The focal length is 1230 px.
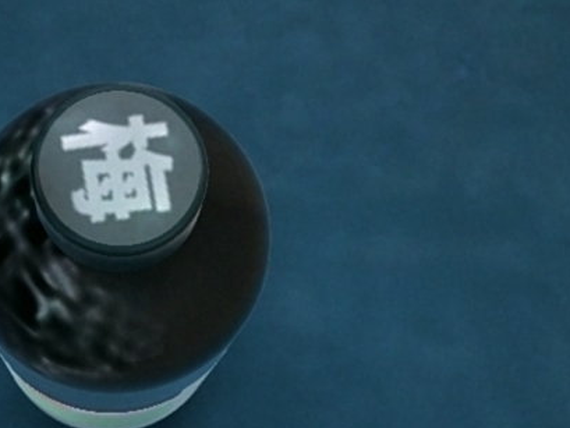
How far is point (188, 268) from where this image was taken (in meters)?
0.229

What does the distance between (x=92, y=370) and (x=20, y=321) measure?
0.67 inches

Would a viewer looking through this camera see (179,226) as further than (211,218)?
No

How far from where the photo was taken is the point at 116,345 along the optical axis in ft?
0.759

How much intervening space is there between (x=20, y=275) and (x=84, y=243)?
34mm

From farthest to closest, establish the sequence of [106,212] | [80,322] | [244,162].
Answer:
[244,162] → [80,322] → [106,212]

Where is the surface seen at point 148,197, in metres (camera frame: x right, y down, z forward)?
(-0.023, -0.003, 0.203)

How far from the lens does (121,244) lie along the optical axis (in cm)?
20.1

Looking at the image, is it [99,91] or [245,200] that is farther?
[245,200]

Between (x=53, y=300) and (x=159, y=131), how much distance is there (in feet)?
0.140

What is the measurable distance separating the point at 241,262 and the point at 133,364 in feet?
0.095

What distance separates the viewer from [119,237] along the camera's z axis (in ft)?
0.659

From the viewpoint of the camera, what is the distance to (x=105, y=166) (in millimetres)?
203

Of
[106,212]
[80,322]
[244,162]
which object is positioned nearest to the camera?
[106,212]

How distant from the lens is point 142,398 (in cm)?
26.3

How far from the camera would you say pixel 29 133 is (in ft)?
0.776

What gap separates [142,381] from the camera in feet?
0.790

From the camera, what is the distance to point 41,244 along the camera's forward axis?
224mm

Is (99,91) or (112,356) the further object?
(112,356)

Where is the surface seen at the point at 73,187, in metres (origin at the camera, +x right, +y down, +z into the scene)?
(-0.035, -0.004, 0.202)

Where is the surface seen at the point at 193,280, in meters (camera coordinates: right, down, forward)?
(-0.017, 0.013, 0.231)

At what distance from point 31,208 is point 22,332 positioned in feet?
0.084
